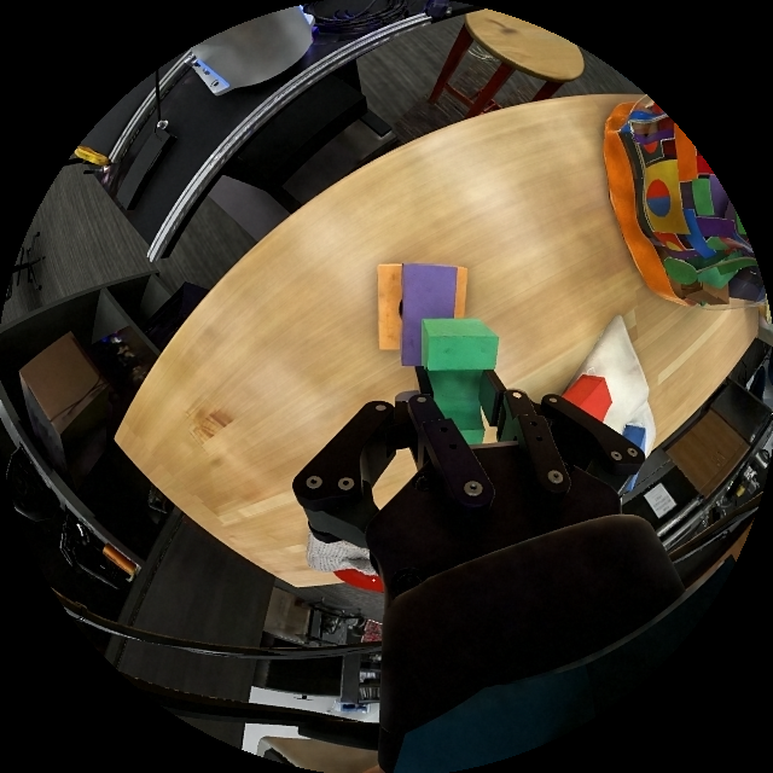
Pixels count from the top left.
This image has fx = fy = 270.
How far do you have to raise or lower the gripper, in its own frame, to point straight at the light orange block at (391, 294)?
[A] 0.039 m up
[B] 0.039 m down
A

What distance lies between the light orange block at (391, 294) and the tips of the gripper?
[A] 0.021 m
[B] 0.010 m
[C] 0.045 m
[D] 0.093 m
D

